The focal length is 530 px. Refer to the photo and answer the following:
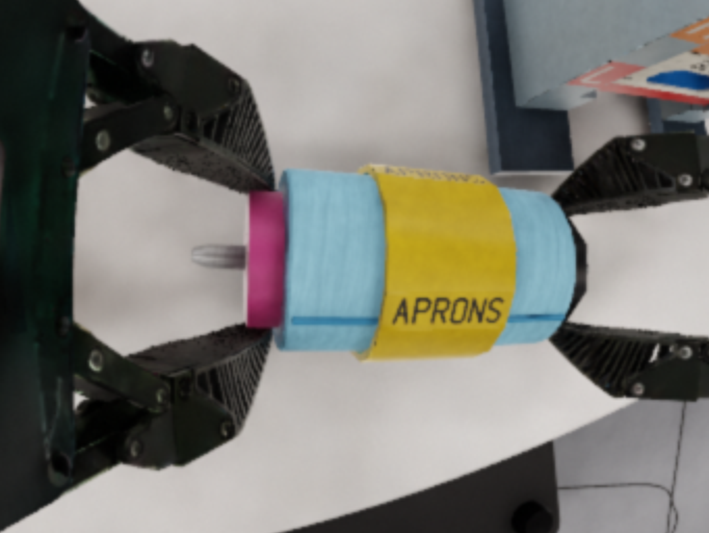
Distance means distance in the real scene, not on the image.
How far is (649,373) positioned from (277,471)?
0.173 meters

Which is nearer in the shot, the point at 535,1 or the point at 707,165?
the point at 707,165

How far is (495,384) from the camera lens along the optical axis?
0.888ft

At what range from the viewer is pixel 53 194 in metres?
0.073

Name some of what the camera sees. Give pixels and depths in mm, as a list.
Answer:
- sleeve (456, 234): 177 mm
- end disc (267, 236): 173 mm
- apron roll (348, 219): 173 mm

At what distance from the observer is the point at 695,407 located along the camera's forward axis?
1.302 m

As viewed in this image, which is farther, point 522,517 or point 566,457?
point 566,457

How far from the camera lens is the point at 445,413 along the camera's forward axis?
10.37 inches

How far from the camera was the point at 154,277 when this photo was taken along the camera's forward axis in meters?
0.229

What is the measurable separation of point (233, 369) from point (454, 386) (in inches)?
5.61

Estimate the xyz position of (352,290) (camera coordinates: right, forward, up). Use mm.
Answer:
(-1, 172, -8)

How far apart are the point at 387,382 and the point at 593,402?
0.132 meters

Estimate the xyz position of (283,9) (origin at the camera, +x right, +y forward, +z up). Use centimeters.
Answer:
(-3.9, 24.1, 12.6)

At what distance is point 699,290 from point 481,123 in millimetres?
202

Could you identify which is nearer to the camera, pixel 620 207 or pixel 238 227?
pixel 620 207

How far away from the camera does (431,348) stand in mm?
189

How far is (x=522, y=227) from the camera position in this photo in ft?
0.623

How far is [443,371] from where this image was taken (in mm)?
263
